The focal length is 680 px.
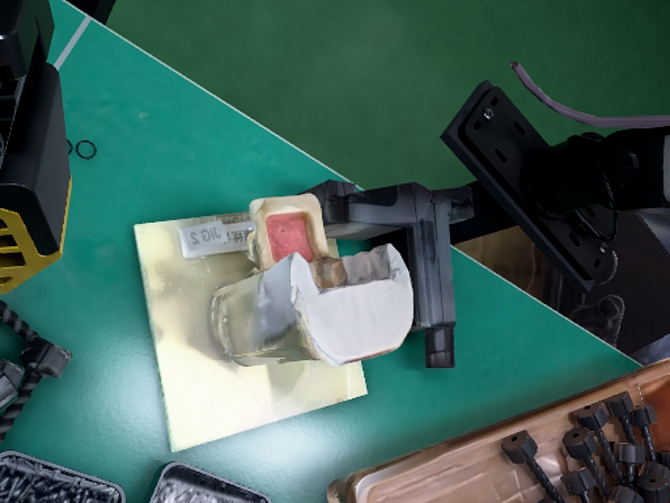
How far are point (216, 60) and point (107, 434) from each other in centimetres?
103.6

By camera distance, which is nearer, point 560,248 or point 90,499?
point 90,499

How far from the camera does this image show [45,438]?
1.336 ft

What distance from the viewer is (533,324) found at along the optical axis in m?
0.621

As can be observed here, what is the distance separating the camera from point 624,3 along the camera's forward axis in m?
2.054

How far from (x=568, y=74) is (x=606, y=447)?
4.808ft

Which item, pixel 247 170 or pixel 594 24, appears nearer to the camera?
pixel 247 170

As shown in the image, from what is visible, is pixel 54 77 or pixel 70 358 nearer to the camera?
pixel 54 77

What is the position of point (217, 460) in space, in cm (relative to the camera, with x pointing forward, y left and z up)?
(45.6, 7.8, -13.9)

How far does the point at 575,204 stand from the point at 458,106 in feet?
3.561

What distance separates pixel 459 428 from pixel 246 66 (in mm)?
998

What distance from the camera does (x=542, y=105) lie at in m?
1.785

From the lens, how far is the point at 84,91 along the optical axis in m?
0.457

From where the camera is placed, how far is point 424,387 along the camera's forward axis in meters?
0.549

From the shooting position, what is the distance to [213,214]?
0.487m

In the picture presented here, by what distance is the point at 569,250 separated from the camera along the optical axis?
0.637 metres

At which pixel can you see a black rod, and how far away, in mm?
[577, 440], 589 mm

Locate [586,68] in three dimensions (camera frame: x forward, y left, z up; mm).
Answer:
(1905, -701, 508)
